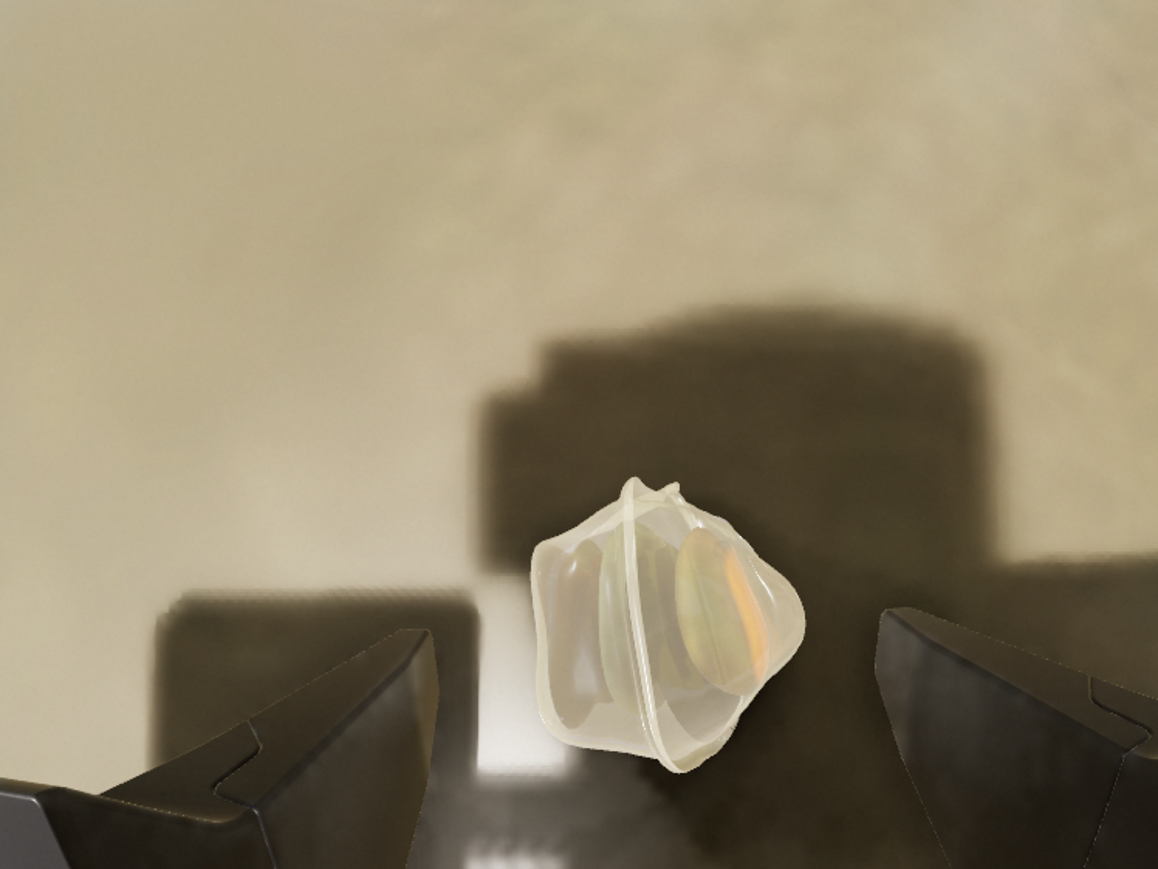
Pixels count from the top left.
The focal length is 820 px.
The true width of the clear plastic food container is 3.4 centimetres.
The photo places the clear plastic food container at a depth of 10.2 centimetres.
